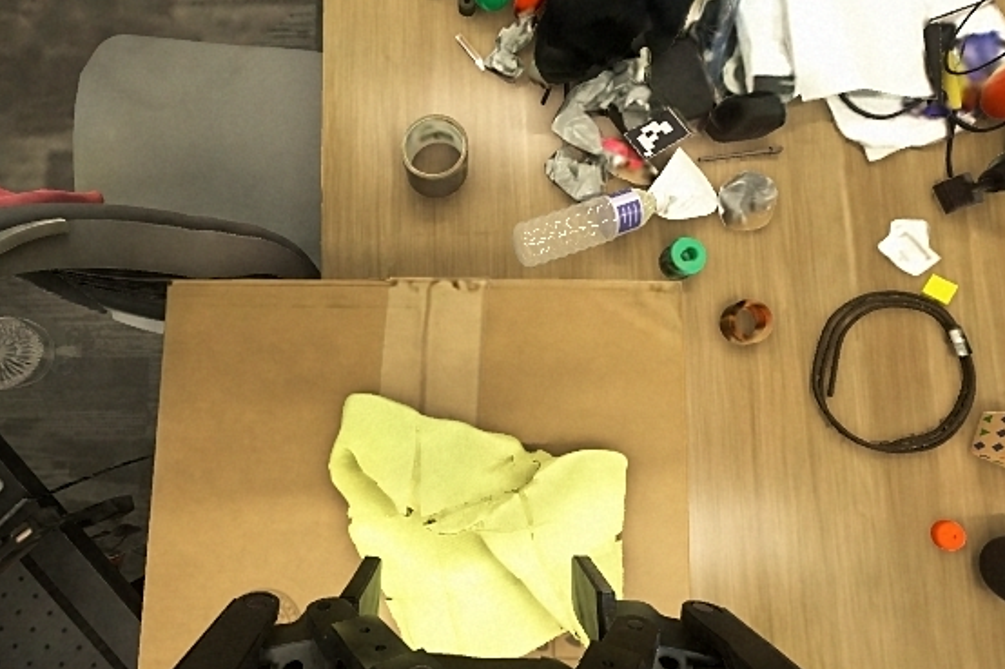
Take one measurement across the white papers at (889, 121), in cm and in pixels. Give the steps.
True span ~ 8.8 cm
Endpoints: (881, 90), (898, 150)
Span in the image = sqrt((898 - 881)**2 + (150 - 90)**2) = 62 px
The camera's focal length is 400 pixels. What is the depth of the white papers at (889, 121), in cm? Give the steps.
Depth = focal length * true span / span in the image = 400 * 8.8 / 62 = 56.8 cm
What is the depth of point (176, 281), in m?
0.28
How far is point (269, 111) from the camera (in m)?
0.72
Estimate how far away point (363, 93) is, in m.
0.56
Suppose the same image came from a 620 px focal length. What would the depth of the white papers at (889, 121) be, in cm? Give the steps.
Depth = focal length * true span / span in the image = 620 * 8.8 / 62 = 88.0 cm
